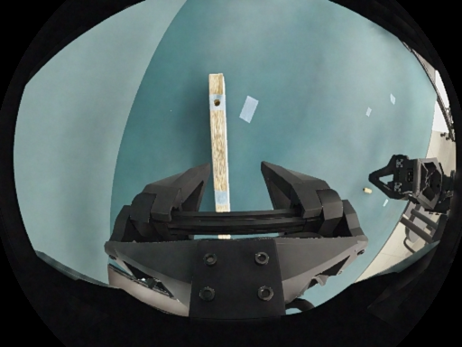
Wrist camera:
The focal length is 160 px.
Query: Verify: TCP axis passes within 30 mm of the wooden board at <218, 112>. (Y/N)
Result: N.
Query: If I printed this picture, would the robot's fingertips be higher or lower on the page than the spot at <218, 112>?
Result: The robot's fingertips are lower in the picture.
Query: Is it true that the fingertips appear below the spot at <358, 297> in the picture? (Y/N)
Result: N.
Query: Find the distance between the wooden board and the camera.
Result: Estimated at 173 mm.
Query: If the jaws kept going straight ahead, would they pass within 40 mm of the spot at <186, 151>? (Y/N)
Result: N.
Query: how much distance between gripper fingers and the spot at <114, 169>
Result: Something like 226 mm.
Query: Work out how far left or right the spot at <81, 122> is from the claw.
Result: That's 190 mm to the left.
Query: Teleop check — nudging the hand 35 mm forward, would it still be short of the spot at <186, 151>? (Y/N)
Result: Y.
